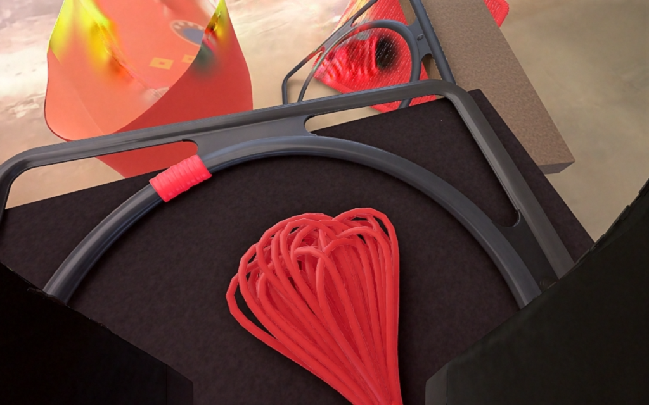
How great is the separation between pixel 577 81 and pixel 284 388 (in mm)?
924

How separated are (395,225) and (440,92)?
0.369 ft

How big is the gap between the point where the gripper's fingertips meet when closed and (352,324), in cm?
5.7

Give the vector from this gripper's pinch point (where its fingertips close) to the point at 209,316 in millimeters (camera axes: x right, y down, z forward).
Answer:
(-56, 12, 74)

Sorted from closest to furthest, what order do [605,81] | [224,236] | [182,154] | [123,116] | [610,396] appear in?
[610,396] < [224,236] < [182,154] < [123,116] < [605,81]

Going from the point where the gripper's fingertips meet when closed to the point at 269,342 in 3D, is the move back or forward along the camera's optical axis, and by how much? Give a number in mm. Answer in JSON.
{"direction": "forward", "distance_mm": 58}

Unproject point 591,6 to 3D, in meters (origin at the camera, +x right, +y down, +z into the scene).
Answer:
(0.749, -0.550, 0.856)

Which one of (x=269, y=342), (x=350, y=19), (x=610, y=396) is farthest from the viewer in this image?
(x=350, y=19)

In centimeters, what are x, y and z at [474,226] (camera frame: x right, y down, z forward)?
(8.8, 1.4, 17.9)

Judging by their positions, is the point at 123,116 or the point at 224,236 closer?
the point at 224,236

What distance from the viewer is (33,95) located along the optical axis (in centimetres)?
66.9

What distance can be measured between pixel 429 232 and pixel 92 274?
19.1 centimetres

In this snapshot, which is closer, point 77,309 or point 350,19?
point 77,309

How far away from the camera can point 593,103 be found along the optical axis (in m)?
0.693

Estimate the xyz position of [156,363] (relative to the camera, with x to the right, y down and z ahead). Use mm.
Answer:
(-36, 35, 66)

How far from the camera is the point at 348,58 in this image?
2.262ft

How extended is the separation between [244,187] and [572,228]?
206 mm

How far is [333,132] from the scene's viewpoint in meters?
0.213

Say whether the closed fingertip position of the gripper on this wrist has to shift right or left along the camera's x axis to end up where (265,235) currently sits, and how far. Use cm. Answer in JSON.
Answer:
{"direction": "left", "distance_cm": 2.6}

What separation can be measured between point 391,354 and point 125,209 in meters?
0.163

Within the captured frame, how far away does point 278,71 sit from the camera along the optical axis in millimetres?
716

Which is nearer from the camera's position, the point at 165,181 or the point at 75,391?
the point at 75,391

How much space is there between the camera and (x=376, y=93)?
222mm

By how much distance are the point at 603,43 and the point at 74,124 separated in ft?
3.732

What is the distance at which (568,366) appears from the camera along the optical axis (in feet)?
0.125

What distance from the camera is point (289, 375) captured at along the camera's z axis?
14.9cm

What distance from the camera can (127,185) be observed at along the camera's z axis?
0.622 ft
